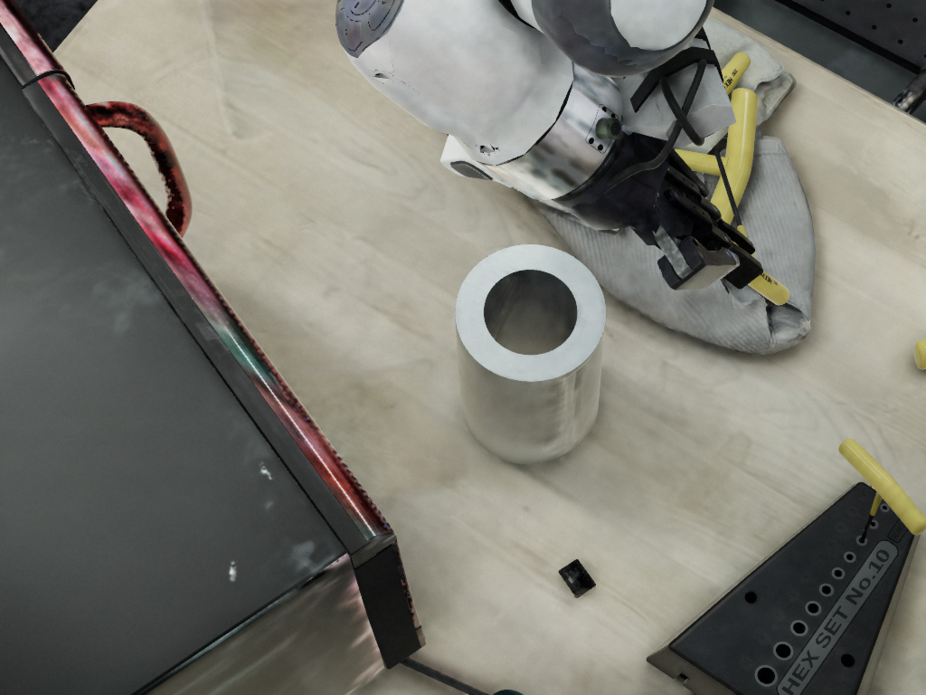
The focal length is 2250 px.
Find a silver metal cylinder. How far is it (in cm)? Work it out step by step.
Position in the image: (524, 383)
Edges: (457, 354), (603, 354)
Size in pixels = 603 - 457 = 146 px
True size: about 9.8 cm
Distance from the camera = focal length * true size / size in pixels = 2250 * 9.8 / 146 = 151.0 cm
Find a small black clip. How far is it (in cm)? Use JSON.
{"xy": [581, 584], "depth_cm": 158.1}
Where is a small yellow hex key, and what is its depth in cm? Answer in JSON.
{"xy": [741, 65], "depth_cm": 171.0}
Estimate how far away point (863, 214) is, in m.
1.697
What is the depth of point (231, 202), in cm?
171.3
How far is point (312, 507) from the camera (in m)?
1.306
